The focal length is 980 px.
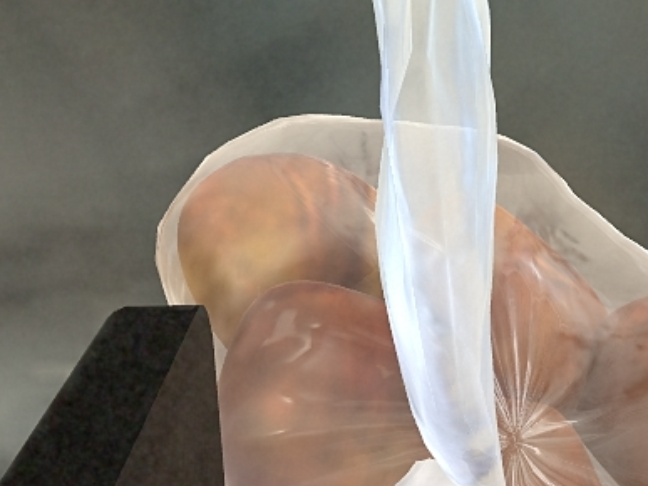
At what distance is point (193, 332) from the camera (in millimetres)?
66

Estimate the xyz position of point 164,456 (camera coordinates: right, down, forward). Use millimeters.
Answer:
(-9, 12, 58)

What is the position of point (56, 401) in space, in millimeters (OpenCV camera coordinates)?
(-15, 9, 57)

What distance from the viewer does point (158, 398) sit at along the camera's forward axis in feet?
0.187

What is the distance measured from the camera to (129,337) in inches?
2.51

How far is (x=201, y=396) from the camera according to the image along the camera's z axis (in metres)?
0.069

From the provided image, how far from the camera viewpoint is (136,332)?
64 mm

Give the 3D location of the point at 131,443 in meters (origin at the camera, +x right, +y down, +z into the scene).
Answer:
(-0.010, 0.010, 0.052)

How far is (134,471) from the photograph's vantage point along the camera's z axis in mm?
52

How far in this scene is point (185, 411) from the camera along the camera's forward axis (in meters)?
0.063

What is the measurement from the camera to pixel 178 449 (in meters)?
0.062

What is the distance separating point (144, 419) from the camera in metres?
0.054
